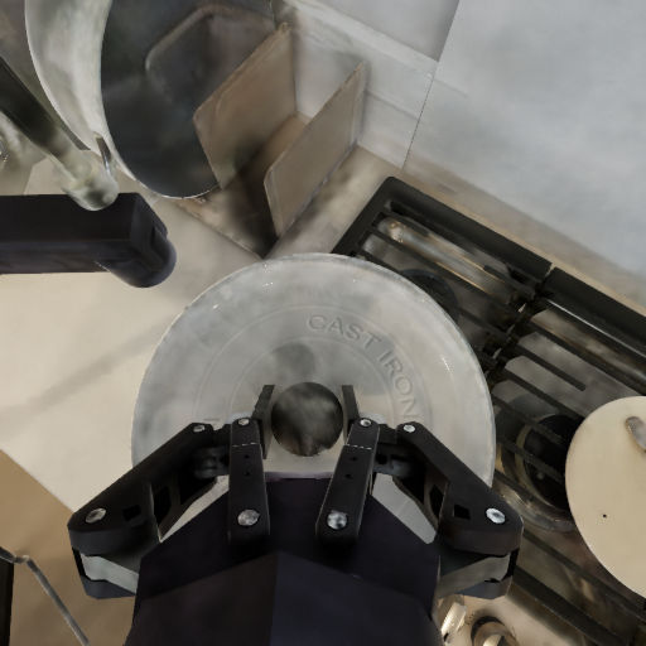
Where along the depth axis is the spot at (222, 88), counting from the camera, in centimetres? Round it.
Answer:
Approximately 40 cm.
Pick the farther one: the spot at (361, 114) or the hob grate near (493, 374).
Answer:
Probably the spot at (361, 114).
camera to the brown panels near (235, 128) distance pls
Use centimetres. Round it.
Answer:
It's about 45 cm away.
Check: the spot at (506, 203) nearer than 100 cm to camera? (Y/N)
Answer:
Y.
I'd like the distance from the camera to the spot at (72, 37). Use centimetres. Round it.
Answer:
28 cm, roughly.
